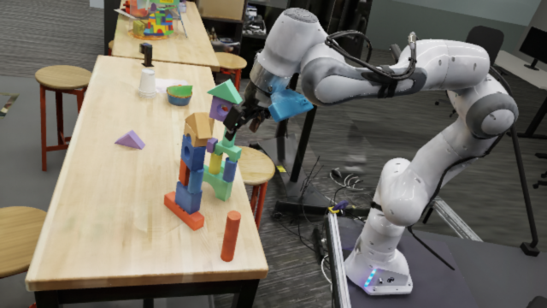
From the camera, how far is the blue block at (184, 199)? Roughly is fine. Say it as you would aloud.
One hundred eighteen centimetres.

What's the z-distance of the wooden triangular roof block at (202, 119) from the camera? Roughly is fine. Say it as you would aloud.
One hundred six centimetres.

Camera-to-pixel (85, 80) range? Roughly is fine. Say it as you would aloud.
Two hundred fifty-two centimetres.

